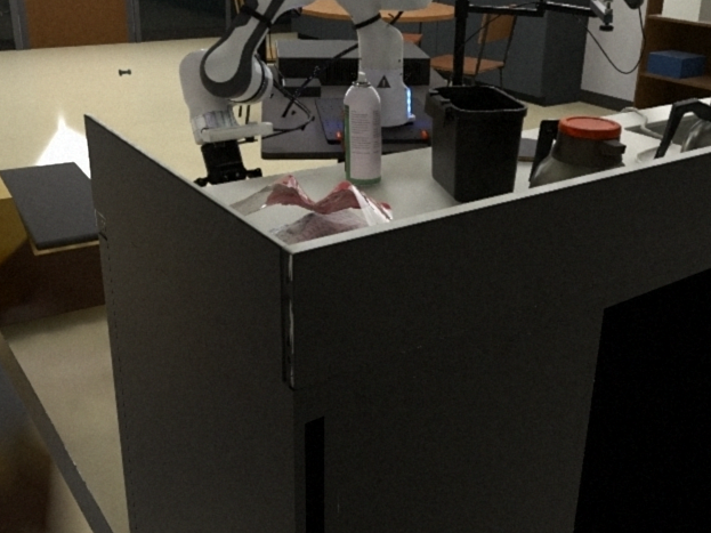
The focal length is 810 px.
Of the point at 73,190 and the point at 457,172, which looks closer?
the point at 457,172

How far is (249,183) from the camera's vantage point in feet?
4.712

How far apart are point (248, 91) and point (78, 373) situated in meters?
1.301

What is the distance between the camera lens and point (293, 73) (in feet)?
8.280

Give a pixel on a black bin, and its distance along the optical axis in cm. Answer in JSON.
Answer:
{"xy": [492, 132], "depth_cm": 129.3}

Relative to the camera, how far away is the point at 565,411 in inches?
44.79

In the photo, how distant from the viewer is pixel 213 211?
91.0 cm

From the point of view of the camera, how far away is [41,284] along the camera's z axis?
104.63 inches

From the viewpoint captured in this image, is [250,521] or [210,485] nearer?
[250,521]

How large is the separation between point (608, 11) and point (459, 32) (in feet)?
1.971

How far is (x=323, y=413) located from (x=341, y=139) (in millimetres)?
1130

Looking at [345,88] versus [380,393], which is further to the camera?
[345,88]

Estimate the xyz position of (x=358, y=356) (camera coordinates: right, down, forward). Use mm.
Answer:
(4, 96, 874)

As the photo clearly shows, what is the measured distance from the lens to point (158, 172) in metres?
1.034

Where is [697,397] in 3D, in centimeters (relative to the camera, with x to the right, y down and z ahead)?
(61.7, 23.7, 144.3)

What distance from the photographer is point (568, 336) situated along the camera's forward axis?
42.53 inches

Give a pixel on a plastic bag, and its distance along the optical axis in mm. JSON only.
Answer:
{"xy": [350, 199], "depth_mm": 1128}

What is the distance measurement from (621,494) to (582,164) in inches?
24.29

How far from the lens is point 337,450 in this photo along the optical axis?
90.4 centimetres
